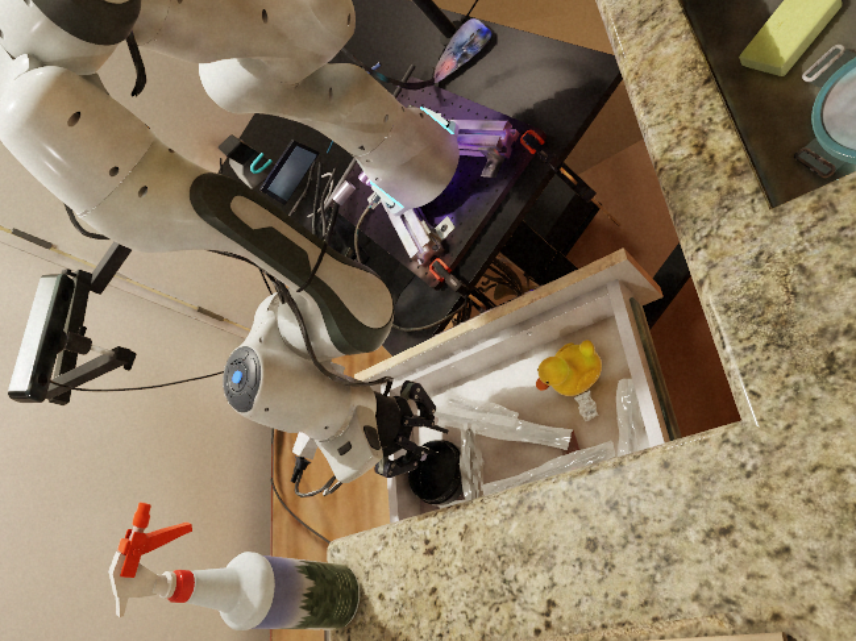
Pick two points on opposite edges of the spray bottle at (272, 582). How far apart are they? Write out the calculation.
Actual size ≈ 8.0 cm
Edge pixels: (272, 557), (272, 628)
Apparent size = 628 - 557 = 71 px
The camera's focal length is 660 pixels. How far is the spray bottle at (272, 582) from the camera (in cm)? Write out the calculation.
Distance from the camera = focal length · actual size / apparent size = 660 · 8.0 / 71 = 74.4 cm
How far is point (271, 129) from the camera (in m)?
1.65
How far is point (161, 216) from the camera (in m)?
0.62
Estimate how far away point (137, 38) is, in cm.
72.3
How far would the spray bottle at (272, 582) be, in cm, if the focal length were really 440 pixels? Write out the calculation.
Distance from the camera = focal length · actual size / apparent size = 440 · 8.0 / 71 = 49.6 cm
